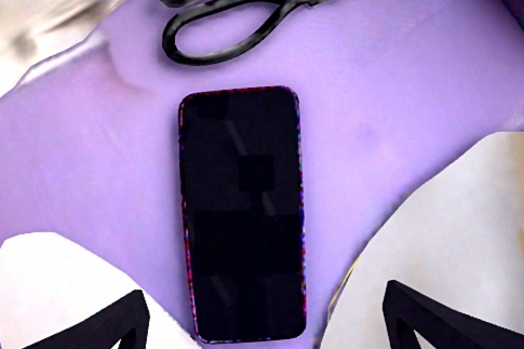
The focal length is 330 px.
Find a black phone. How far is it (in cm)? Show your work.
Location: (246, 148)
Edge pixels: (182, 218), (304, 212)
Size in the image = sqrt((304 - 182)^2 + (218 - 212)^2) = 122 px
True size ≈ 7.2 cm
Distance = focal length * true size / size in the image = 330 * 7.2 / 122 = 19.5 cm
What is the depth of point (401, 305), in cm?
9.8
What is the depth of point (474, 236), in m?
0.191
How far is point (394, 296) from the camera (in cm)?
10.4
